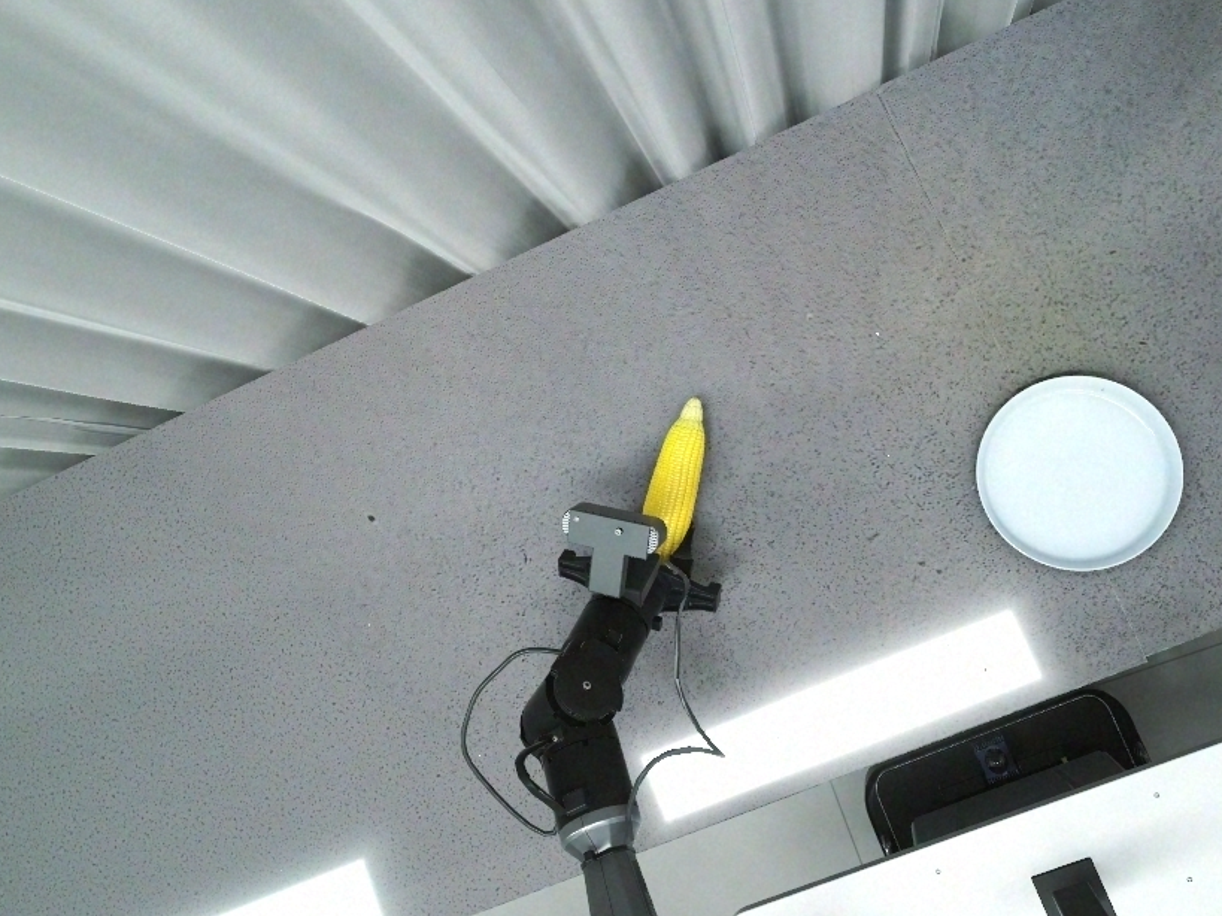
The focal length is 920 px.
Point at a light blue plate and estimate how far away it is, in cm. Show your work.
Position in the image: (1061, 475)
Edges: (976, 473), (1182, 473)
Span in the image = 1182 - 976 = 206 px
True span ≈ 16.8 cm
Depth = focal length · true span / span in the image = 920 · 16.8 / 206 = 75.0 cm
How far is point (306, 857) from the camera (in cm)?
91.3
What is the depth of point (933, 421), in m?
0.835
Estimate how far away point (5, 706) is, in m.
0.990
